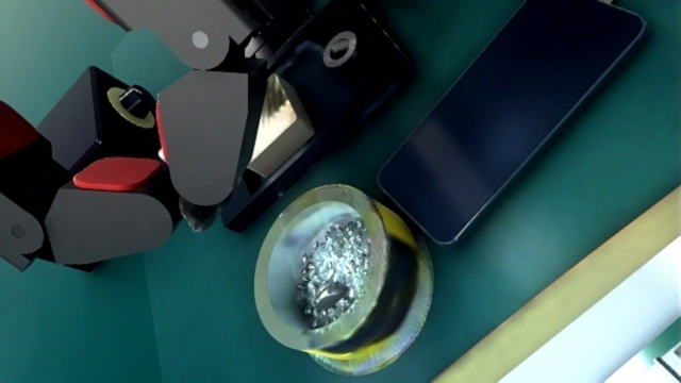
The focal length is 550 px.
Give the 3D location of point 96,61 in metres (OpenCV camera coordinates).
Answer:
(-0.317, -0.169, 0.716)

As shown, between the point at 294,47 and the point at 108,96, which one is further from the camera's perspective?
the point at 108,96

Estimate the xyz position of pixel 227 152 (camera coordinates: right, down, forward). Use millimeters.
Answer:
(-44, -15, 212)

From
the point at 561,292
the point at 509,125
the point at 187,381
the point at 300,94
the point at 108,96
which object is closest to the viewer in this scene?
the point at 561,292

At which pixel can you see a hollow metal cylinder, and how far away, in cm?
(351, 62), 38.3 cm

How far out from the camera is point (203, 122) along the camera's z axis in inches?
8.21

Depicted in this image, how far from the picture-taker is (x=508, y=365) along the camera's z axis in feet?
0.84

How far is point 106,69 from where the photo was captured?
2.245ft

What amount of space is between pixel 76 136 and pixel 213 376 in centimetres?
22.6

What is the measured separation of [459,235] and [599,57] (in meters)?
0.12

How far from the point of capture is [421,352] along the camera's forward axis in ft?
0.95

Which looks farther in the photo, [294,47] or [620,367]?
[294,47]

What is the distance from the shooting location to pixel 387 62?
379 mm

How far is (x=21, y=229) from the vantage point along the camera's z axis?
0.749 ft

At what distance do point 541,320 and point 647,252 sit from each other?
5.4 centimetres

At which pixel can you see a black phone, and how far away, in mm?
[497, 105], 305 mm

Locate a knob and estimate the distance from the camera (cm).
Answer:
(136, 104), 47.8 cm

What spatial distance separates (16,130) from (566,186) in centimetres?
25.7

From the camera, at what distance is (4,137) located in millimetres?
231

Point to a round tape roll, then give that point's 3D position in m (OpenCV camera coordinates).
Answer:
(338,238), at (-0.001, 0.029, 0.341)

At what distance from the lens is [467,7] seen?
0.36 metres
